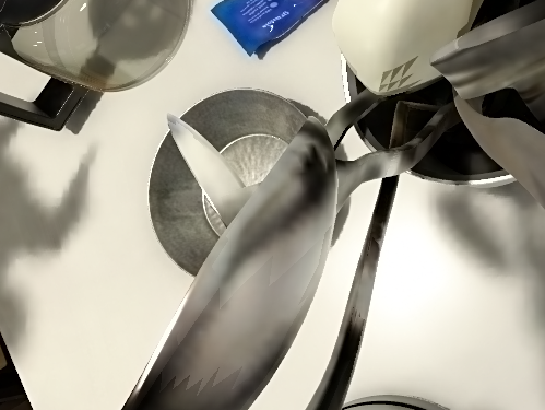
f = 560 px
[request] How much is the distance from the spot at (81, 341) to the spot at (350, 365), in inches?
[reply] Approx. 14.3 in.
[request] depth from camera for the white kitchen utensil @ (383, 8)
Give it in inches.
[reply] Approx. 6.7 in.
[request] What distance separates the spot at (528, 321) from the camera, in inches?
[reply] Approx. 12.4 in.
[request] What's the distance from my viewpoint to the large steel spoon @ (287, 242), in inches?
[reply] Approx. 3.2 in.
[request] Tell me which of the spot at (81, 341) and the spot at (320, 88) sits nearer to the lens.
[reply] The spot at (320, 88).
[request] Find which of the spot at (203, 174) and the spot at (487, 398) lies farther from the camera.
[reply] The spot at (487, 398).
